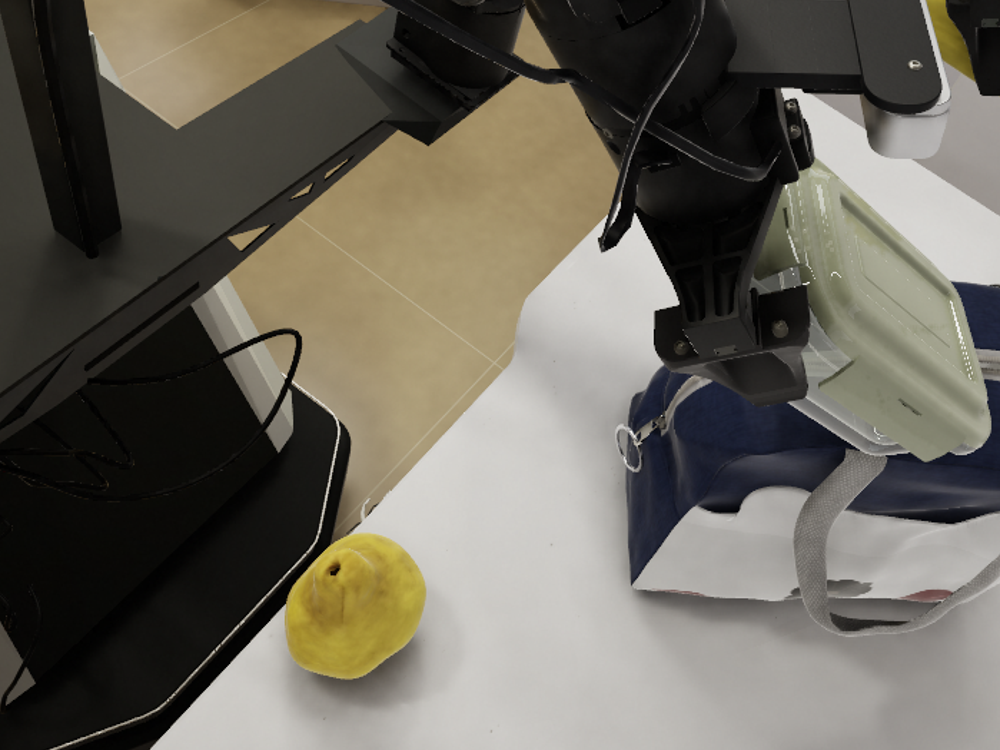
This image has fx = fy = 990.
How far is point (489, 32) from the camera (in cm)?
76.8
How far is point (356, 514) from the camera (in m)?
1.361
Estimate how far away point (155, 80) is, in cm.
172.6
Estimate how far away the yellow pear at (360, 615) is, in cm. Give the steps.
Actual size ≈ 6.3 cm
Endpoints: (310, 566), (396, 651)
Apparent size = sqrt((396 - 310)^2 + (651 - 566)^2) = 121 px
Depth = focal length * actual size / apparent size = 990 * 6.3 / 121 = 51.5 cm
